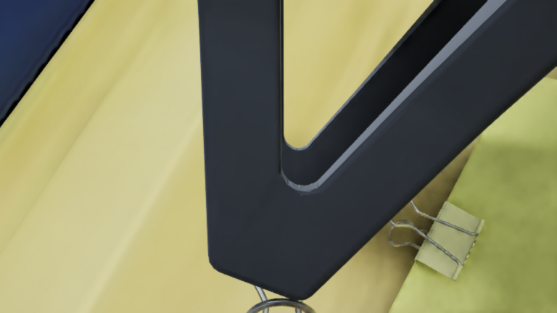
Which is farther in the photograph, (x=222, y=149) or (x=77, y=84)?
(x=77, y=84)

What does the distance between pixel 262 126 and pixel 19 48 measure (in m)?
0.347

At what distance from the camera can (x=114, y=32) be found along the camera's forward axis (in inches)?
15.78

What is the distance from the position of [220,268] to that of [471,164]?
7.42 inches

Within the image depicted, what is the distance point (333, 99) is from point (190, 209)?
0.280 feet

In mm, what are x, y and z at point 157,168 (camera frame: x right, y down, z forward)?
(-60, 6, 324)

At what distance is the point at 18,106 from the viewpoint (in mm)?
391

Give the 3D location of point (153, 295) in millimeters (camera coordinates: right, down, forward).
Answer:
(-54, 60, 283)

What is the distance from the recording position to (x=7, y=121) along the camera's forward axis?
1.266 feet

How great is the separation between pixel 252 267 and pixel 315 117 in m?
0.226

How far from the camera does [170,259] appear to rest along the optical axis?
291mm

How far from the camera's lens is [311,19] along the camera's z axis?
348mm

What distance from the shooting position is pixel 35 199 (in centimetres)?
34.1

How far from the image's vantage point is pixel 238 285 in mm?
272

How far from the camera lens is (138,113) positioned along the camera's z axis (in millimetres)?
352

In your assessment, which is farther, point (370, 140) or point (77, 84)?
point (77, 84)
